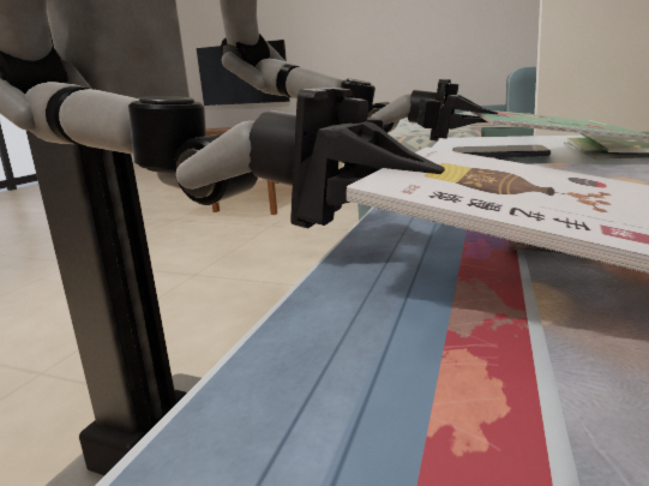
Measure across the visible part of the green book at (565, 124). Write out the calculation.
Physical size: about 24.4 cm
Edge pixels: (477, 115), (640, 132)
Size in pixels = sqrt((640 - 477)^2 + (132 - 115)^2) = 164 px
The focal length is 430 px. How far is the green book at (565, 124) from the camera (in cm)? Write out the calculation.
Depth = focal length * physical size / size in pixels = 430 * 24.4 / 164 = 64.0 cm
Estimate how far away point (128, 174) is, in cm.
74.3
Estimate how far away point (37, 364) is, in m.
1.52
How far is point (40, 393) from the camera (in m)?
1.36
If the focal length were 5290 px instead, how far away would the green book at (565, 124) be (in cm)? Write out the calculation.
Depth = focal length * physical size / size in pixels = 5290 * 24.4 / 164 = 787.0 cm
